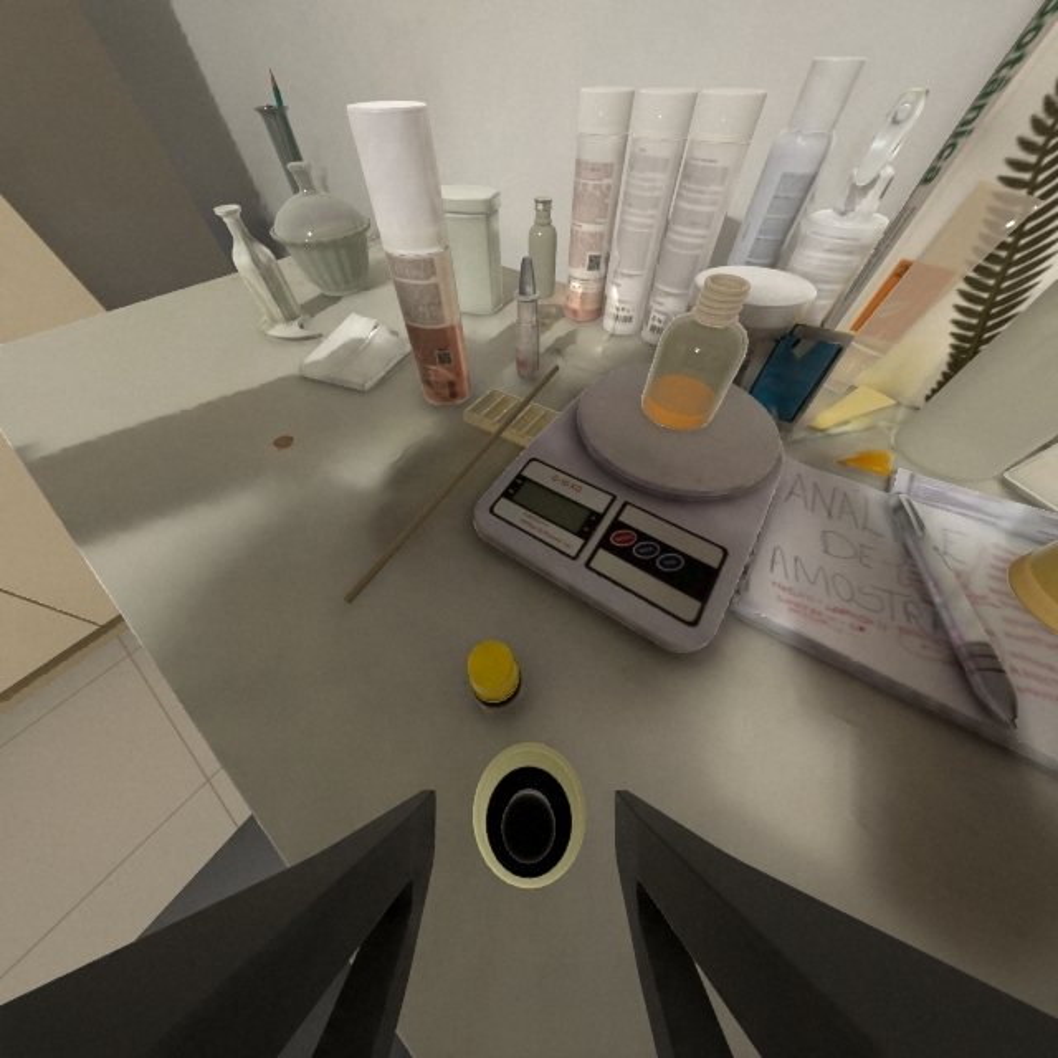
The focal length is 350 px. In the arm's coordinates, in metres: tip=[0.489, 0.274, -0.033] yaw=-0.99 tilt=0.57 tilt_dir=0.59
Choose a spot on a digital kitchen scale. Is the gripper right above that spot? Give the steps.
Digital kitchen scale: pixel (617, 493)
Where the gripper would land: (526, 813)
Error right in the picture ≈ 0.061 m
Error up in the picture ≈ 0.167 m
Picture right, in the arm's axes = (cos(yaw), sin(yaw)) = (cos(-0.99), sin(-0.99)) = (0.549, -0.836)
Picture up, in the arm's axes = (-sin(yaw), cos(yaw)) = (0.836, 0.549)
Move = error right × picture right + error up × picture up = 0.061 × (0.549, -0.836) + 0.167 × (0.836, 0.549) = (0.173, 0.041) m
Goal = tip + move = (0.489, 0.274) + (0.173, 0.041) = (0.662, 0.315) m
Length of the move = √(0.173² + 0.041²) = 0.178 m
Lined up (within 0.02 m)? 0.178 ≥ 0.02, so no
